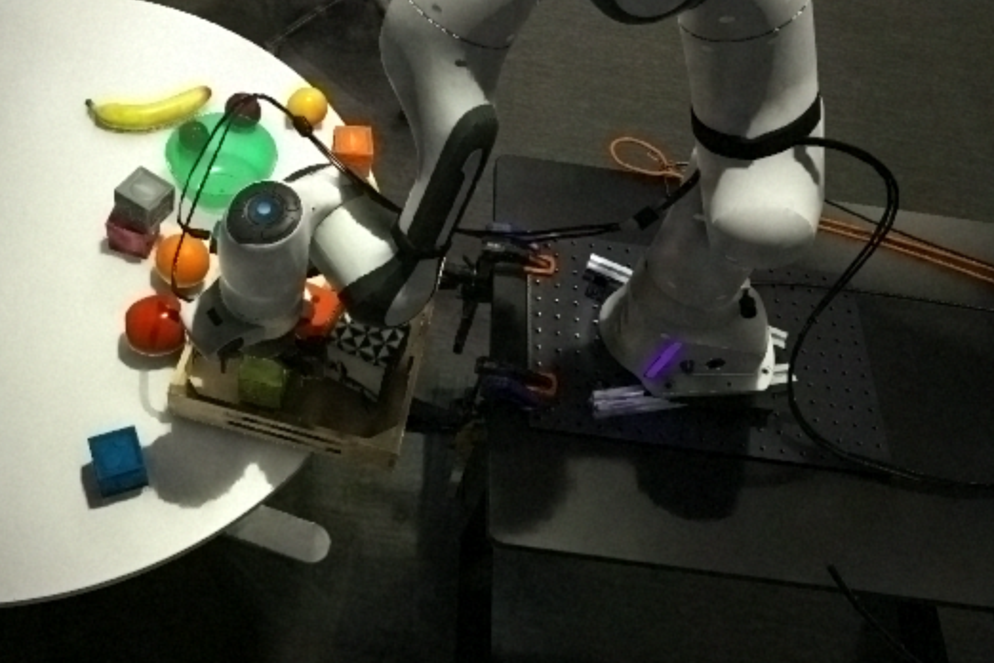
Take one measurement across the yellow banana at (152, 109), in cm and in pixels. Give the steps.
Real span ≈ 15.9 cm
Opposite edges: (97, 116), (205, 103)
Span in the image = √((205 − 97)² + (116 − 103)²) = 109 px
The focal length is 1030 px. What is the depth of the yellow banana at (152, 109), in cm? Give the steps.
Distance = focal length × real span ÷ span in the image = 1030 × 15.9 ÷ 109 = 150.2 cm
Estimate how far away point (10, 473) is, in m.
1.193
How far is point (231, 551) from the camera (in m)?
1.926
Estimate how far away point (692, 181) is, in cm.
100.3
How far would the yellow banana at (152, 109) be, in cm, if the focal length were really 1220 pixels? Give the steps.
Distance = focal length × real span ÷ span in the image = 1220 × 15.9 ÷ 109 = 178.0 cm
